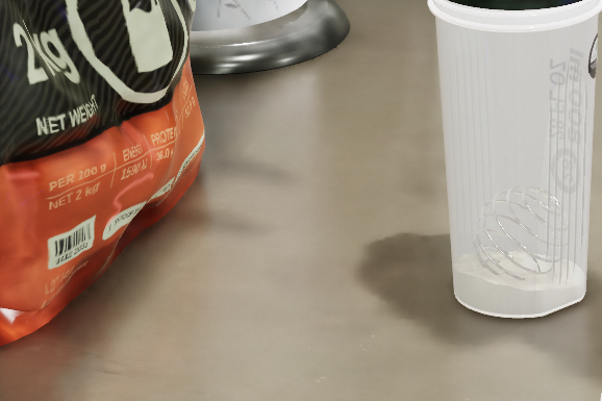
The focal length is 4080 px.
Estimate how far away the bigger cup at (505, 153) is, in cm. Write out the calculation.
Actual span ≈ 7.7 cm
Opposite edges: (444, 153), (591, 154)
Span in the image = √((591 - 444)² + (154 - 153)²) = 147 px
Depth = focal length × actual span / span in the image = 4080 × 7.7 / 147 = 213.7 cm
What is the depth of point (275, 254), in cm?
225.8
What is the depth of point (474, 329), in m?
2.155
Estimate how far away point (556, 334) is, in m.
2.146
